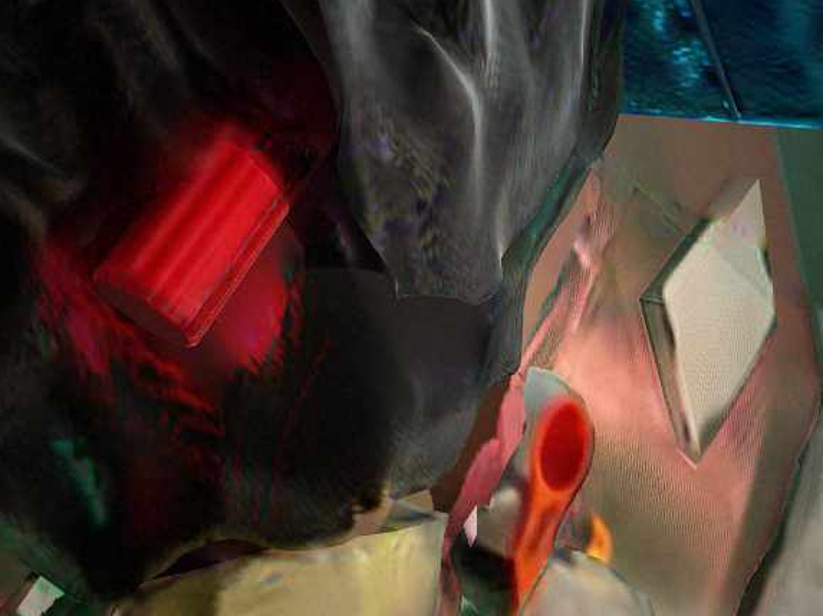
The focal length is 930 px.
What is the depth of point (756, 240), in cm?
110.3
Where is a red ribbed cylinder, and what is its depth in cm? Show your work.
Pixel: (178, 273)
Edge pixels: (136, 321), (314, 64)
Apparent span = √((314 − 136)² + (321 − 64)²) = 313 px
Real span ≈ 9.8 cm
Distance = focal length × real span / apparent span = 930 × 9.8 / 313 = 29.1 cm
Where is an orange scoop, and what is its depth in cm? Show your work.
Pixel: (549, 450)
Edge pixels: (515, 571), (569, 383)
Apparent span = √((569 − 515)² + (571 − 383)²) = 196 px
Real span ≈ 15.4 cm
Distance = focal length × real span / apparent span = 930 × 15.4 / 196 = 73.1 cm
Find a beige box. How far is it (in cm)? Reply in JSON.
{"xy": [684, 310], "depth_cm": 98.3}
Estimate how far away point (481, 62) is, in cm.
31.8
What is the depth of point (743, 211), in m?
1.060
